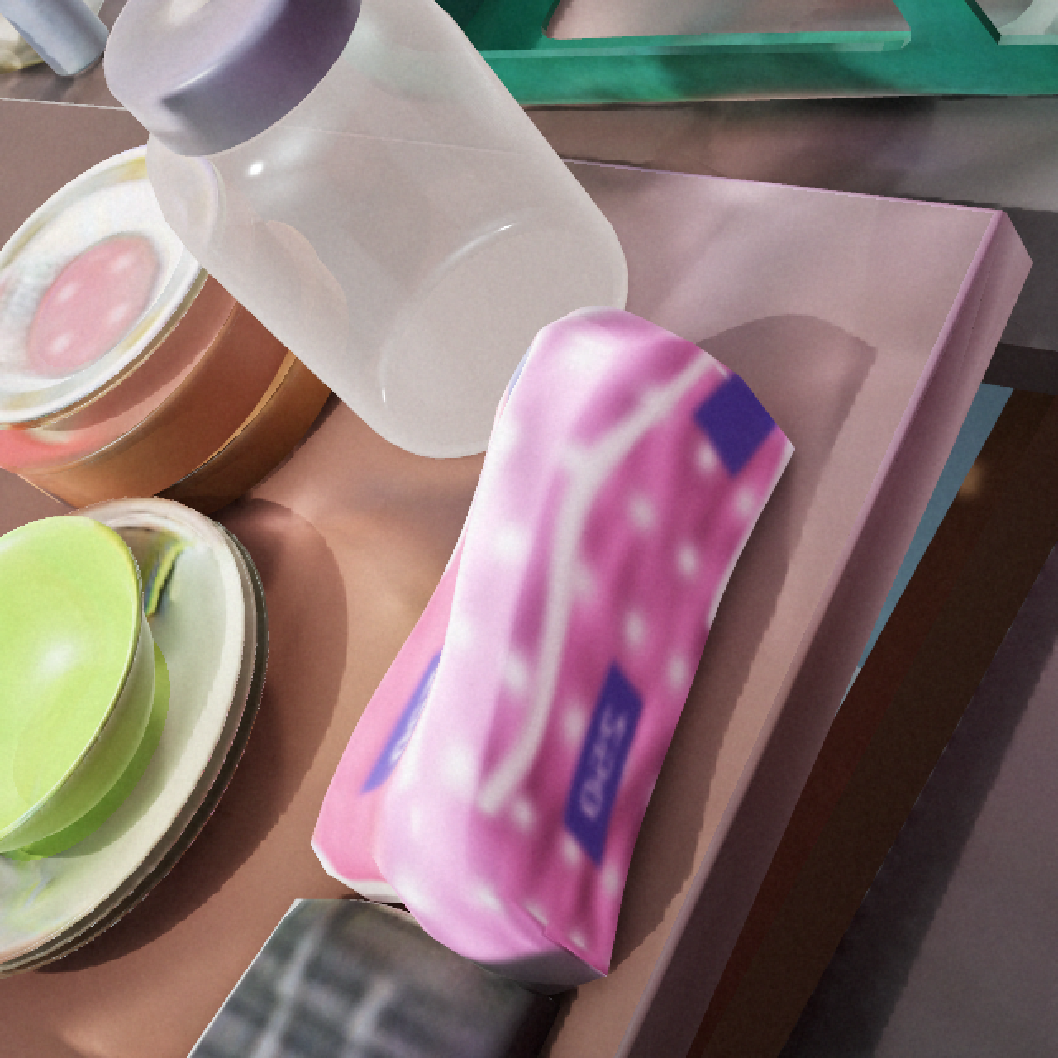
How long is the pink plastic package please (metres)?
about 0.203 metres
Planning a pinch grasp: is the pink plastic package narrower than the 0.06 metres finger gap?
no
I want to know how far the clear jar located at <425, 237> is from the pink plastic package located at <582, 668>. Give it in metres.
about 0.170 metres
Range to the pink plastic package (metres)?
about 0.549 metres
